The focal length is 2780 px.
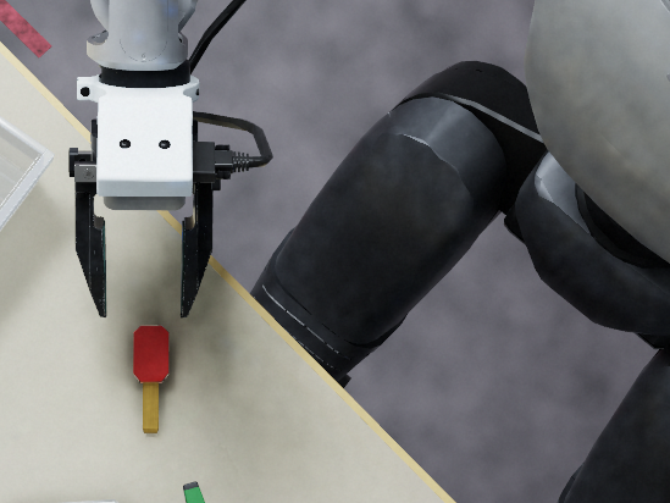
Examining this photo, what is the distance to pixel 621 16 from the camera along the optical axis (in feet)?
4.38

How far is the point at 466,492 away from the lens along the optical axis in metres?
2.36

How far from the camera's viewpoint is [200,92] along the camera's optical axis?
7.991 ft

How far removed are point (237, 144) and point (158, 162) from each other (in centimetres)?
103.0

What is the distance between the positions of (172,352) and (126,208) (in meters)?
0.18

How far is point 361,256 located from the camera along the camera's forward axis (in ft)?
5.72

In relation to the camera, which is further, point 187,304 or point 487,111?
point 487,111

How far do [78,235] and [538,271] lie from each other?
13.34 inches

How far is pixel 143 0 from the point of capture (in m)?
1.45

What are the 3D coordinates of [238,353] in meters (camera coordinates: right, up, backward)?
(-0.055, -0.058, -1.573)

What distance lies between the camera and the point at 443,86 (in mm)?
1731

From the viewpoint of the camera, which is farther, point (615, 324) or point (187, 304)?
point (615, 324)

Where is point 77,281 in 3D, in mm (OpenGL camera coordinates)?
(-146, -17, -1577)

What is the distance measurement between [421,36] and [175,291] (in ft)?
3.04

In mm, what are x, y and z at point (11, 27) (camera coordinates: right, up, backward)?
(-284, 197, -2437)

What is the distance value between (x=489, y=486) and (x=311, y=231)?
655mm

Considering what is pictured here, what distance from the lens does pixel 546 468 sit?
93.38 inches

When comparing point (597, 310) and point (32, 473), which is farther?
point (597, 310)

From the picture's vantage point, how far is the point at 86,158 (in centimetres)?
150.6

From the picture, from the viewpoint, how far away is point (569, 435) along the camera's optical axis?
2.38m

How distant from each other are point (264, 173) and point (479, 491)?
0.33 meters
